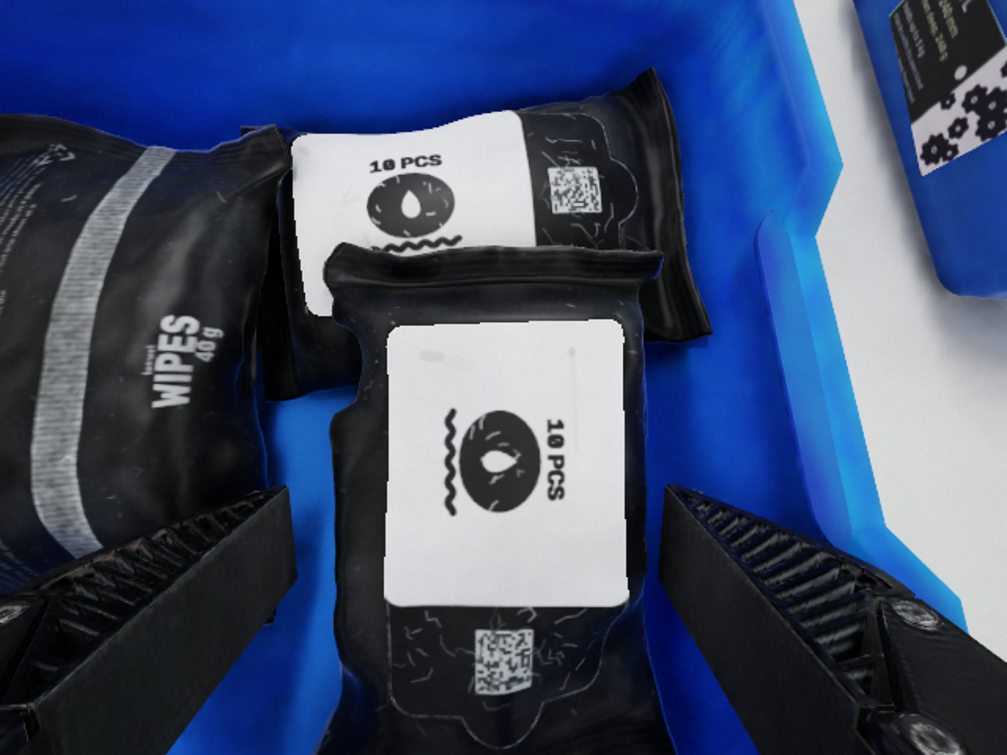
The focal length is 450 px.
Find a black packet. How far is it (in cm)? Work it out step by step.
Position in the image: (521, 390)
Endpoints: (335, 498), (647, 498)
Size in the image = 647 - 335 = 312 px
Actual size ~ 7.5 cm
Depth = focal length * actual size / size in the image = 450 * 7.5 / 312 = 10.8 cm
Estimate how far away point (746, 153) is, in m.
0.113
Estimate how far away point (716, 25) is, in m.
0.120
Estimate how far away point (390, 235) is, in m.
0.122
